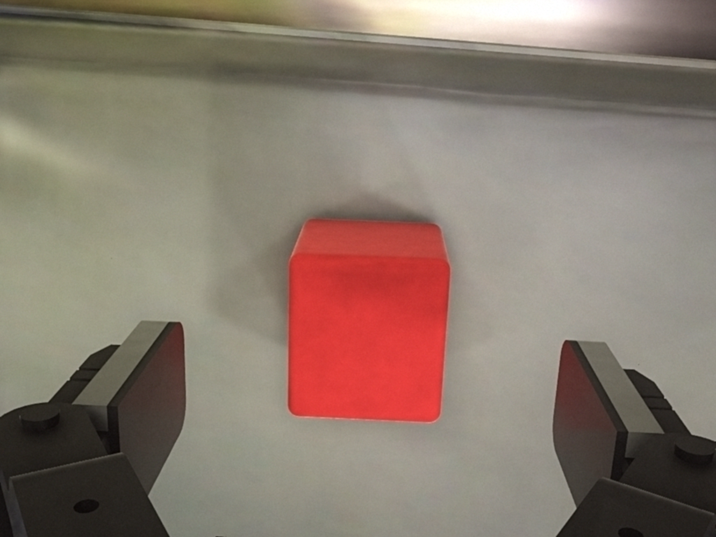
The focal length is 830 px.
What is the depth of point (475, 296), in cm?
22.2
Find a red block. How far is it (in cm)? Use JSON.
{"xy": [357, 368], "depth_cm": 18.9}
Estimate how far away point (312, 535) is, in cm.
24.6
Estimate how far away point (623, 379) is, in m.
0.13
